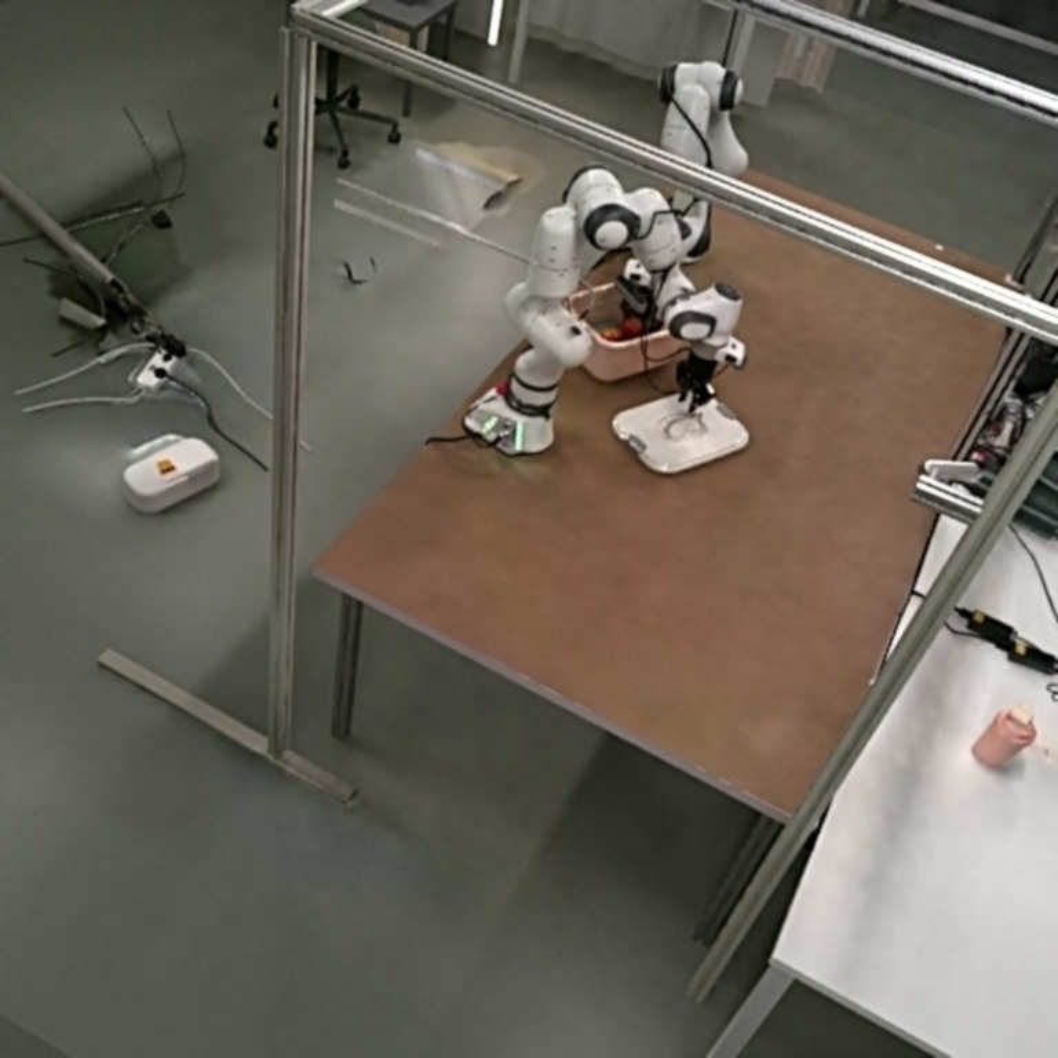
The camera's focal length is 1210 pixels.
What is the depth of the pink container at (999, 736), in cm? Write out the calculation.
Actual size ≈ 15.6 cm
Edges: (981, 761), (1033, 709)
Size in pixels = √((1033 - 981)² + (761 - 709)²) = 74 px
Depth = focal length · actual size / size in pixels = 1210 · 15.6 / 74 = 255.1 cm
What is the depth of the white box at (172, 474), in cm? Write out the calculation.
Actual size ≈ 29.3 cm
Edges: (126, 497), (215, 453)
Size in pixels = √((215 - 126)² + (497 - 453)²) = 99 px
Depth = focal length · actual size / size in pixels = 1210 · 29.3 / 99 = 358.1 cm
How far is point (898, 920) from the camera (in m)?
2.27
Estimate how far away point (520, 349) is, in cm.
328.4
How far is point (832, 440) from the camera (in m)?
3.23
